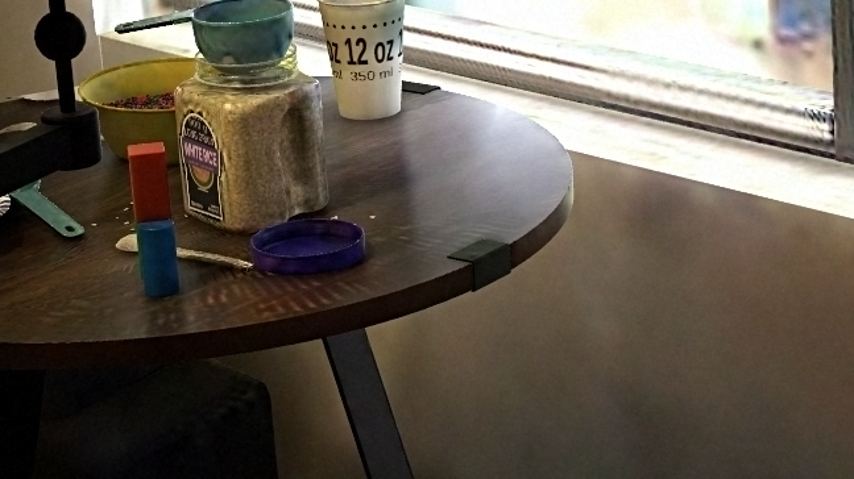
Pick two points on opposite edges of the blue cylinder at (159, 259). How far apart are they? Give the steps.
True size ≈ 6.3 cm
Edge pixels: (155, 221), (163, 297)
Size in pixels = √((163 − 155)² + (297 − 221)²) = 76 px
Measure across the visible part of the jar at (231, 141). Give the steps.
True size ≈ 13.0 cm
Edge pixels: (178, 146), (324, 133)
Size in pixels = √((324 − 178)² + (146 − 133)²) = 147 px
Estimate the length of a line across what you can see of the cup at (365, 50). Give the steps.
True size ≈ 7.4 cm
Edge pixels: (328, 50), (403, 50)
Size in pixels = 403 − 328 = 75 px
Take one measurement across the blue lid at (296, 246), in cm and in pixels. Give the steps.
True size ≈ 9.6 cm
Edge pixels: (250, 246), (364, 246)
Size in pixels = 364 − 250 = 114 px
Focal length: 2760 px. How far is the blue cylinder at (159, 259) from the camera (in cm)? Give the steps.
Depth = focal length × true size ÷ size in pixels = 2760 × 6.3 ÷ 76 = 228.8 cm
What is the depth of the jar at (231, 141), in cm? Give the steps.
Depth = focal length × true size ÷ size in pixels = 2760 × 13.0 ÷ 147 = 244.1 cm
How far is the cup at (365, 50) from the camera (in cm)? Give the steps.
Depth = focal length × true size ÷ size in pixels = 2760 × 7.4 ÷ 75 = 272.3 cm
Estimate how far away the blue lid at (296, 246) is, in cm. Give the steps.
Depth = focal length × true size ÷ size in pixels = 2760 × 9.6 ÷ 114 = 232.4 cm
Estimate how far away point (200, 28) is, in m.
2.41
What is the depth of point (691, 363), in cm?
320.3
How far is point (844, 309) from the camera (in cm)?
300.7
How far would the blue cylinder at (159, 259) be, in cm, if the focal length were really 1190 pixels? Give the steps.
Depth = focal length × true size ÷ size in pixels = 1190 × 6.3 ÷ 76 = 98.6 cm
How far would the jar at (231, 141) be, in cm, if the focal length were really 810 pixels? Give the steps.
Depth = focal length × true size ÷ size in pixels = 810 × 13.0 ÷ 147 = 71.6 cm
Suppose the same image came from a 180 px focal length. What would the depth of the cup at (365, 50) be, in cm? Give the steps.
Depth = focal length × true size ÷ size in pixels = 180 × 7.4 ÷ 75 = 17.8 cm
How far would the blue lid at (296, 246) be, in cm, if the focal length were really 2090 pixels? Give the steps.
Depth = focal length × true size ÷ size in pixels = 2090 × 9.6 ÷ 114 = 176.0 cm
